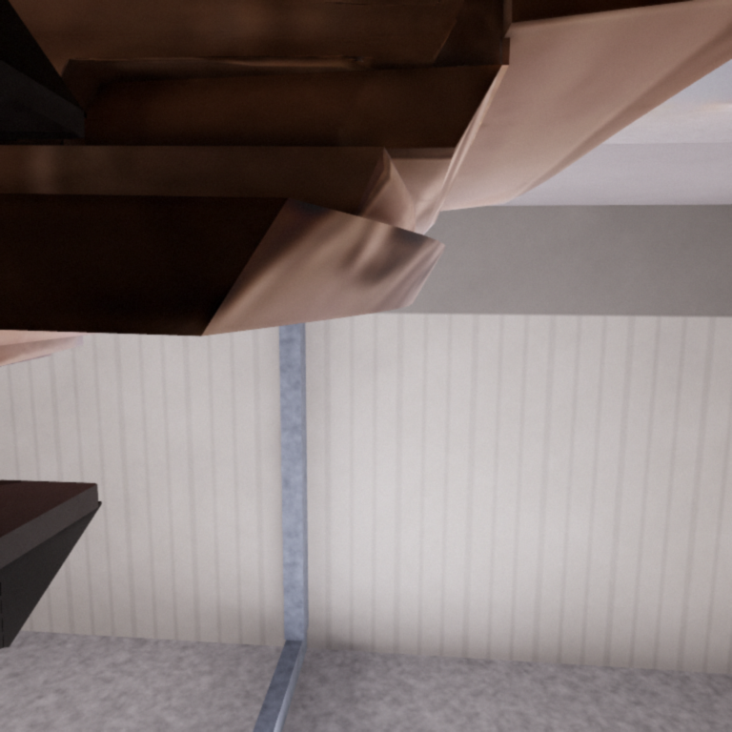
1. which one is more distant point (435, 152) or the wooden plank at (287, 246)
Point (435, 152).
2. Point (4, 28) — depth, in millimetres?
Approximately 111 millimetres.
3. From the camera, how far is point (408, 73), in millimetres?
Approximately 163 millimetres.
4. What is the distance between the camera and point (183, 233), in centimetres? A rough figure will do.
Approximately 8 centimetres.
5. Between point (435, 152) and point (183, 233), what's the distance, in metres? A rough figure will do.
Approximately 0.11 metres.
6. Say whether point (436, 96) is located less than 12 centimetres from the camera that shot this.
No.
